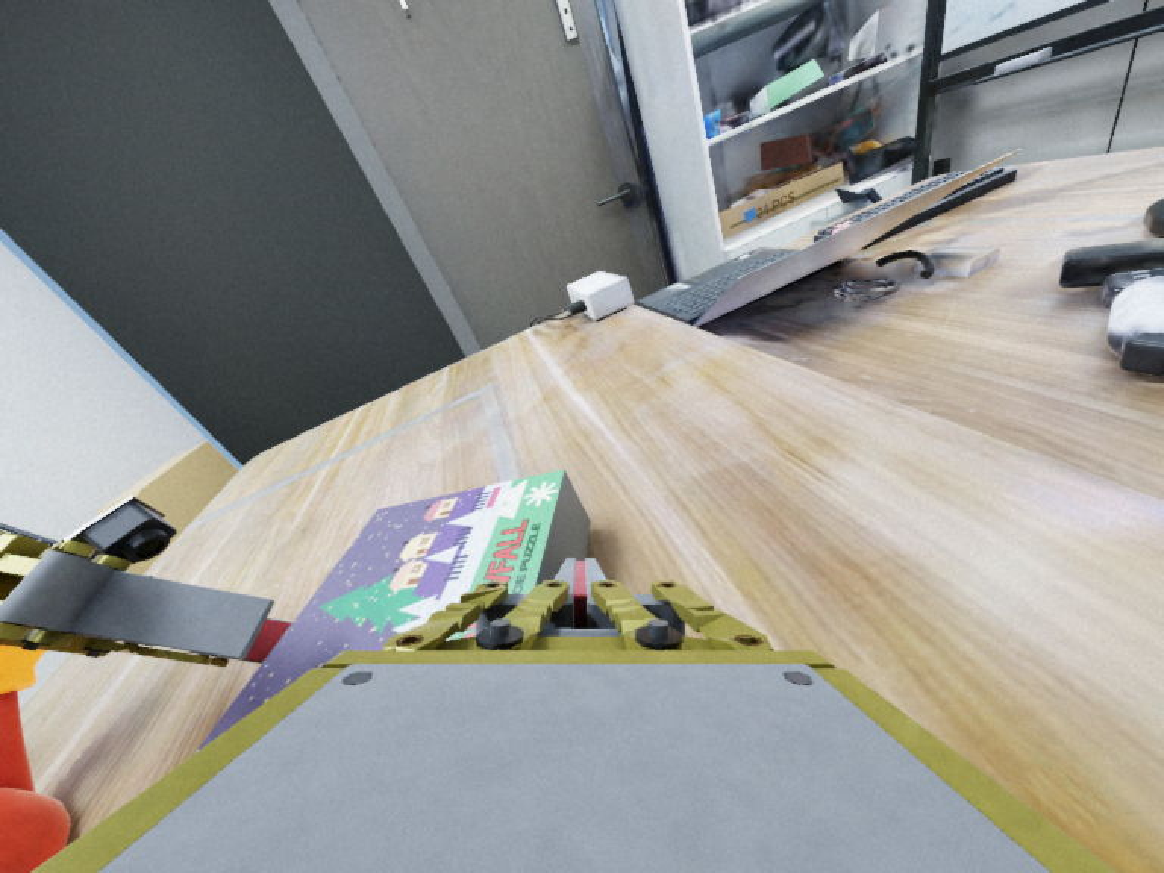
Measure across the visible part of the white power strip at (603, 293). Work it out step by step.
Physical size ~ 7.7 cm
Opposite edges: (584, 303), (628, 283)
Size in the image = sqrt((628 - 584)**2 + (303 - 283)**2) = 48 px
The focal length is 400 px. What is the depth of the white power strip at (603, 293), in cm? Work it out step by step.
Distance from the camera = focal length * physical size / size in the image = 400 * 7.7 / 48 = 64.2 cm
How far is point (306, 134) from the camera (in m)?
1.412
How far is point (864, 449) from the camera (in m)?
0.246
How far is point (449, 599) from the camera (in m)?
0.193
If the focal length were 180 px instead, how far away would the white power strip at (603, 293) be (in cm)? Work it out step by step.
Distance from the camera = focal length * physical size / size in the image = 180 * 7.7 / 48 = 28.9 cm
